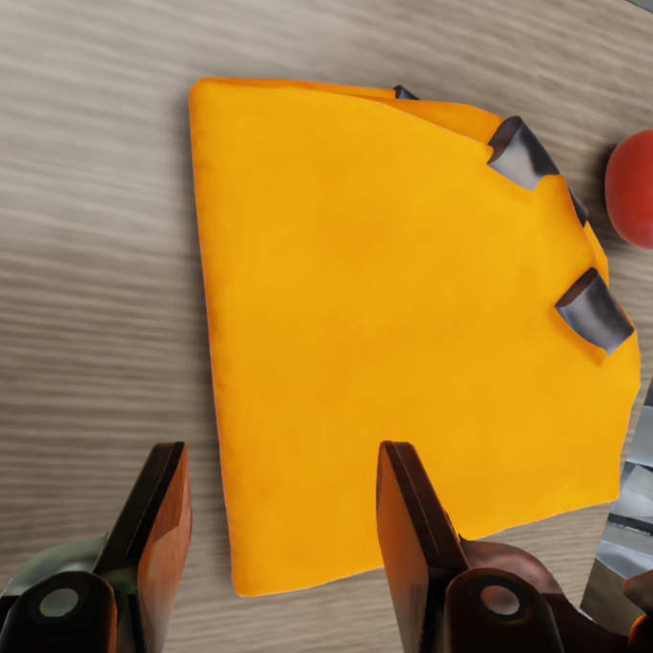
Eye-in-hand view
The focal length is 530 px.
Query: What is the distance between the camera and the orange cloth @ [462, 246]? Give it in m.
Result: Roughly 0.157 metres.
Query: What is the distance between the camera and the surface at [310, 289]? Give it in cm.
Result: Roughly 14.4 centimetres.
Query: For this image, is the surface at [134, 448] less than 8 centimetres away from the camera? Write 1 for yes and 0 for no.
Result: 0
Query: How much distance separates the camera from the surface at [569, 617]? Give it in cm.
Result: Roughly 6.9 centimetres.
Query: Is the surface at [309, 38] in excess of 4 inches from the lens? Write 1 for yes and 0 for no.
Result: 1
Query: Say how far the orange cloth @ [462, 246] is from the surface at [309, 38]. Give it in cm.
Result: Roughly 7.3 centimetres.
